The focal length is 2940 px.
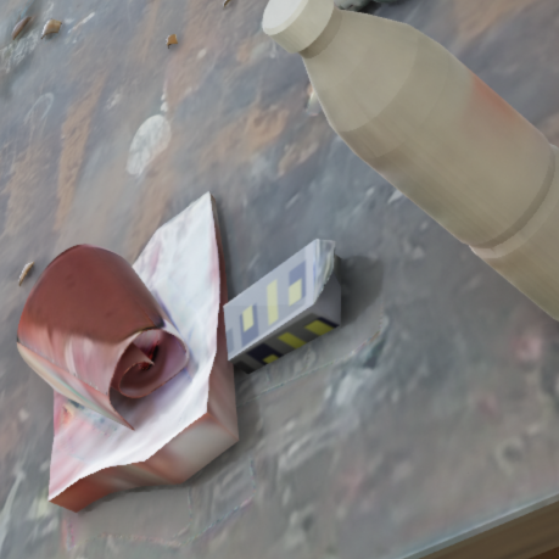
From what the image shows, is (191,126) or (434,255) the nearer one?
(434,255)

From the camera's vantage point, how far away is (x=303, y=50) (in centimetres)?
128.6

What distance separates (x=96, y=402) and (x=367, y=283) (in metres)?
0.170

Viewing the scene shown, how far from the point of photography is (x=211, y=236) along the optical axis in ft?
5.490

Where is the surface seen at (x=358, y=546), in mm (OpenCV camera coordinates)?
(38, 129, 1420)

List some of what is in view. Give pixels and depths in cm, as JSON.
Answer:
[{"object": "small printed box", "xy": [308, 305], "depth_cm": 153.1}, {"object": "rolled red brown sandpaper", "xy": [111, 334], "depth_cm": 158.4}, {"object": "bottle", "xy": [430, 140], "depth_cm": 130.1}]

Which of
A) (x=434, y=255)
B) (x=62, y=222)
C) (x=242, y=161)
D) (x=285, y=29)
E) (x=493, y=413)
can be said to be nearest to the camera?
(x=285, y=29)

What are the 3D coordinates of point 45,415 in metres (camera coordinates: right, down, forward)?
(-0.136, 0.079, 1.711)

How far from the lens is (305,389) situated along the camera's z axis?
1.530 m

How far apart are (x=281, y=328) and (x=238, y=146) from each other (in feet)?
0.687

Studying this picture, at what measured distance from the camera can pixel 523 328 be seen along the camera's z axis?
142.3 centimetres

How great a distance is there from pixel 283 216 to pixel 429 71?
357mm

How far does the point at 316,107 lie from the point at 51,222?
0.772 ft

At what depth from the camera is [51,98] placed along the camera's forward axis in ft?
6.370

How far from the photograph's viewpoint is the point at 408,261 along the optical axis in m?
1.527

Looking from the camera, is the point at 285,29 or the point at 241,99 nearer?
the point at 285,29

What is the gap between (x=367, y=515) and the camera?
1429 millimetres

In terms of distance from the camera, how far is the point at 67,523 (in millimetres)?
1626
